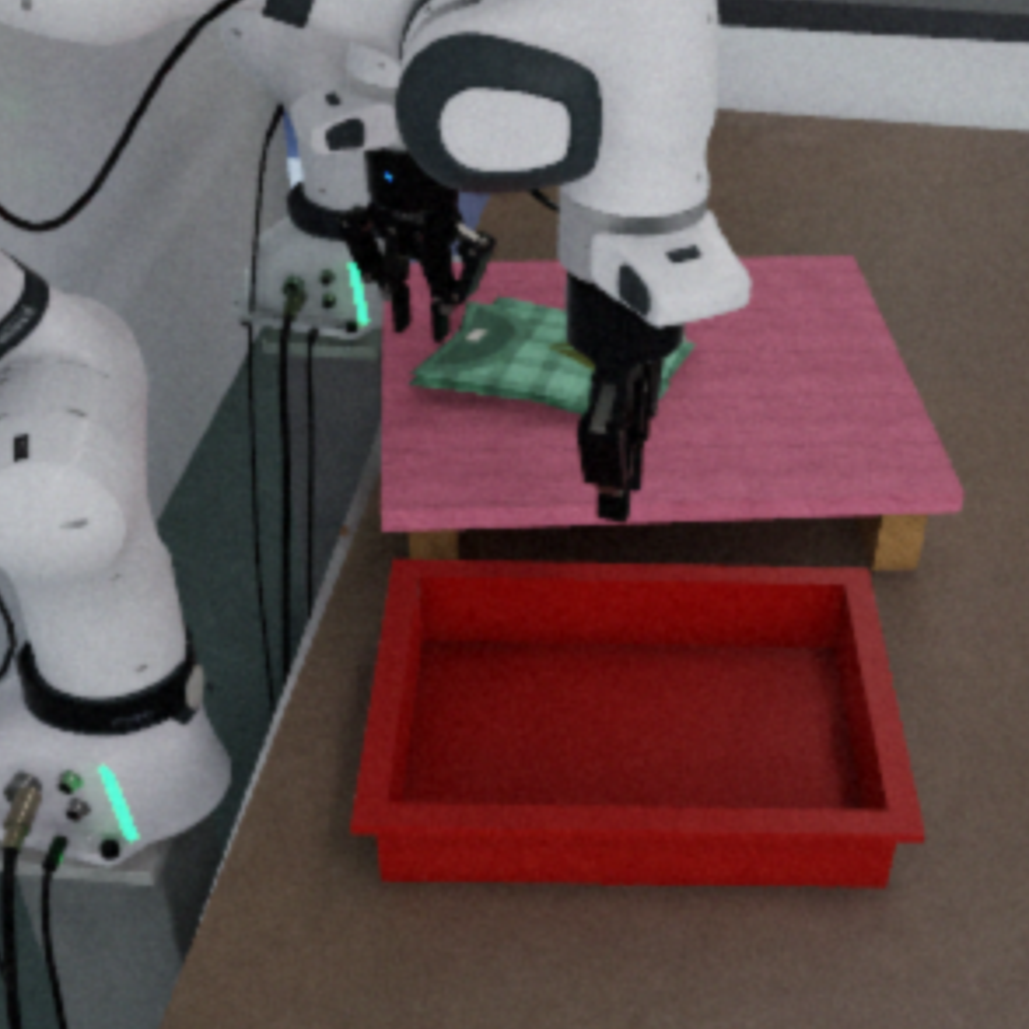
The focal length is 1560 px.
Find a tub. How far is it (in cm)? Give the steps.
Pixel: (677, 705)
Edges: (368, 719), (902, 728)
Apparent span = sqrt((902 - 368)**2 + (728 - 719)**2) = 534 px
Actual span ~ 38.2 cm
Distance = focal length * actual span / apparent span = 1560 * 38.2 / 534 = 111.6 cm
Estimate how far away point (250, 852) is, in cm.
110.4
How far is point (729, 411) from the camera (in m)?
1.38
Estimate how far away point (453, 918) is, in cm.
106.5
